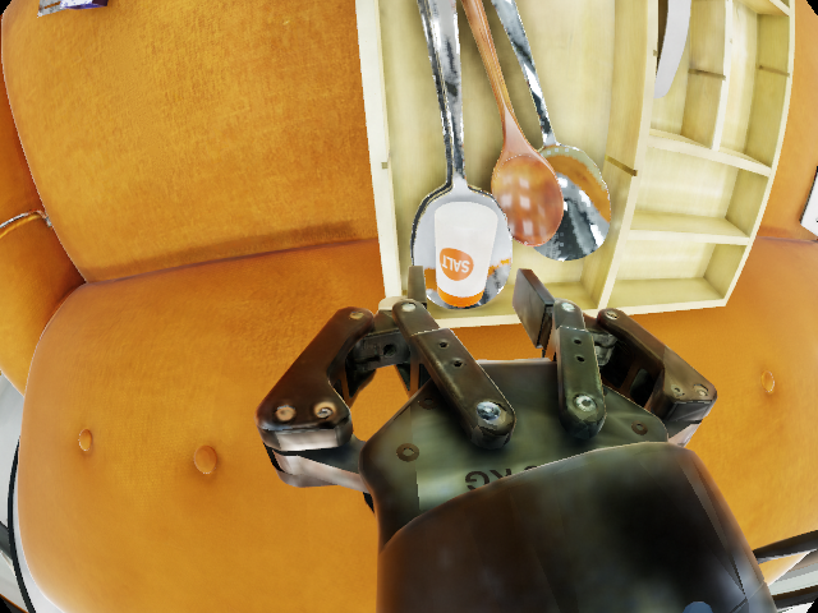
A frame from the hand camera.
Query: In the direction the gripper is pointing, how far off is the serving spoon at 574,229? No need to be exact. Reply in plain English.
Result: Projected onto the approach axis, the distance from the fingertips to the serving spoon at 574,229 comes to 5 cm.
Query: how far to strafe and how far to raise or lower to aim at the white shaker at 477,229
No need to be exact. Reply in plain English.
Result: The in-plane displacement between the gripper axis and the white shaker at 477,229 amounts to 0 cm to the right and 3 cm up.
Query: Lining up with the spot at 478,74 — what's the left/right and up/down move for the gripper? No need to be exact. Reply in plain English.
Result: For a straight-on approach to the spot at 478,74, shift the end effector 1 cm to the right and 11 cm up.
